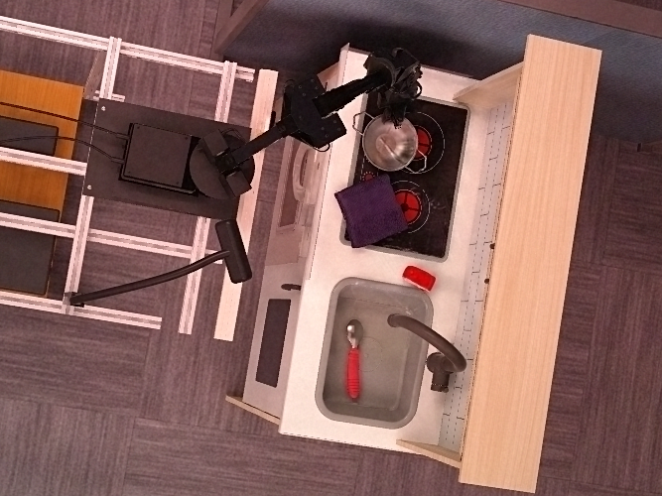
What's the depth to the point at (45, 392)? Use m. No need to be exact.
Answer: 2.8
Let me check the distance from the red-handled spoon at (356, 332) to the silver metal wok at (389, 141). Use m. No need to be exact.
Answer: 0.3
Please report the distance between the lens and the silver metal wok at (389, 141). Use m. No need to be exact.
Answer: 2.3
Is the separation between the folded purple towel at (379, 207) and the camera under 1 m? True or false?
Answer: false
